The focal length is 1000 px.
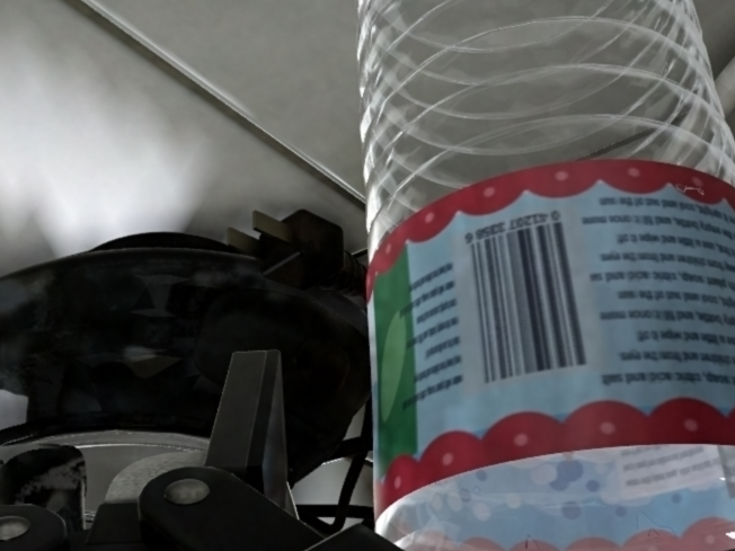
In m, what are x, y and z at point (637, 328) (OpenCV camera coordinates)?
(0.034, 0.007, 0.126)

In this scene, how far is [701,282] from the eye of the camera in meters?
0.131

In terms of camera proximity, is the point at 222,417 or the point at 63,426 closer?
the point at 222,417

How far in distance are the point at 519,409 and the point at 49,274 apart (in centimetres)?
22.2

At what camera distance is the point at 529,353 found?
0.126 meters

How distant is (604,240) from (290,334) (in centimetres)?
20.6

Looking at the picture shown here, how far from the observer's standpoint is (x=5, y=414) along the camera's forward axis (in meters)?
0.320

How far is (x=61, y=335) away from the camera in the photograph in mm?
310

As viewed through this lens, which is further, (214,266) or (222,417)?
(214,266)

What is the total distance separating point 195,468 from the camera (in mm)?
112

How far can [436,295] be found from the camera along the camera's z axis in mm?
139

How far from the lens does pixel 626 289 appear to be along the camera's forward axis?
0.128m

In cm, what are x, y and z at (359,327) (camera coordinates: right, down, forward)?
(-0.3, 1.8, 35.0)

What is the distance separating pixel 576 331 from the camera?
0.126 m

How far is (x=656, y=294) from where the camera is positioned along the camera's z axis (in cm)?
12.8

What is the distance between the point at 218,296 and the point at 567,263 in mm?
197

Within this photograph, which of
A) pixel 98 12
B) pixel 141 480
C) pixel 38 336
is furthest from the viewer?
pixel 38 336

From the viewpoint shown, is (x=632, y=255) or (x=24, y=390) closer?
(x=632, y=255)

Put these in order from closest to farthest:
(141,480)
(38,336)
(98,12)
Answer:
(141,480) → (98,12) → (38,336)

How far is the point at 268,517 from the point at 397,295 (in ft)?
0.166

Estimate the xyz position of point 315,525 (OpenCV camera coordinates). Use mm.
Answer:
(-29, 138, 549)

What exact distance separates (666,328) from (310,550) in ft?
0.192
